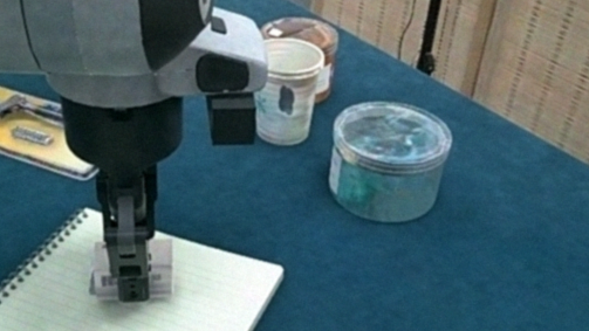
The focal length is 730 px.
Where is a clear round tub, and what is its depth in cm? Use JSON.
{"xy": [412, 201], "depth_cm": 62.7}
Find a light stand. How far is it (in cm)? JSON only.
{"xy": [427, 67], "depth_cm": 124.6}
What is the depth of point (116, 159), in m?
0.434
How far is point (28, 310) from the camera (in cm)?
52.5
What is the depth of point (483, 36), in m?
1.347
